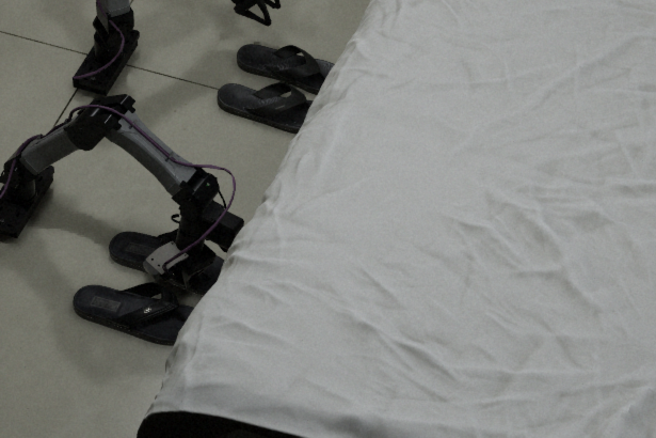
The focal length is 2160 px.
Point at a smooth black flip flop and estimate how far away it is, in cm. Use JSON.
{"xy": [142, 323], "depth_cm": 436.7}
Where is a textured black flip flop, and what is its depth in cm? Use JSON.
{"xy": [269, 111], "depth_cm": 477.5}
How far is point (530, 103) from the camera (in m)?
4.19
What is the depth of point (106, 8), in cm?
472.8
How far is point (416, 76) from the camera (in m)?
4.23
